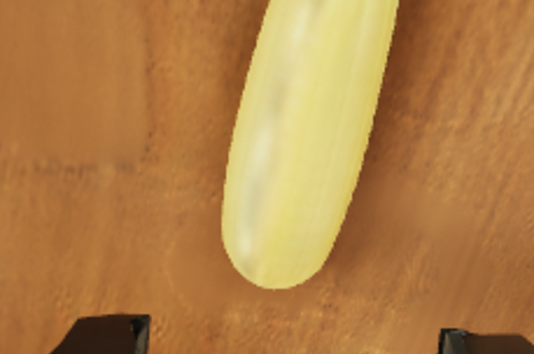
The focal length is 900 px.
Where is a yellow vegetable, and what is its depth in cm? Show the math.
Pixel: (294, 203)
Edges: (245, 86), (372, 118)
Apparent size = √((372 - 245)² + (118 - 86)²) = 131 px
Actual size ≈ 2.9 cm
Depth = focal length · actual size / apparent size = 900 · 2.9 / 131 = 19.9 cm
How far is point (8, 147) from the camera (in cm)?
23.5
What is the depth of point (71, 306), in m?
0.258
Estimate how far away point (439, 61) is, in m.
0.220
